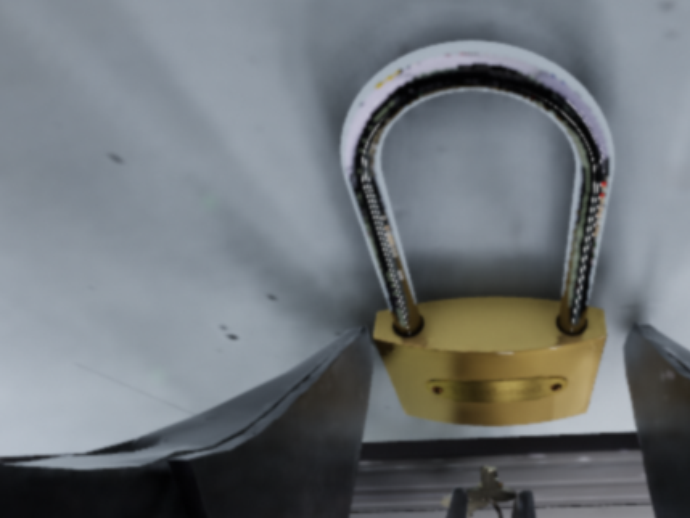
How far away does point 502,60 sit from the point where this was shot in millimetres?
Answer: Approx. 75 mm
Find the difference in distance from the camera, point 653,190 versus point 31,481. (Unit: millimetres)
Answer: Approx. 43 mm
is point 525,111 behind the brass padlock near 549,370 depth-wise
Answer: No
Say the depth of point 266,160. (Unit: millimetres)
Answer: Approx. 114 mm
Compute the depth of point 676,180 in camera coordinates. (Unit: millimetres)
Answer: Approx. 93 mm
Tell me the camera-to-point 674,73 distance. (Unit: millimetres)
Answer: Approx. 79 mm
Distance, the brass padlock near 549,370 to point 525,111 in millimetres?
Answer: Approx. 66 mm
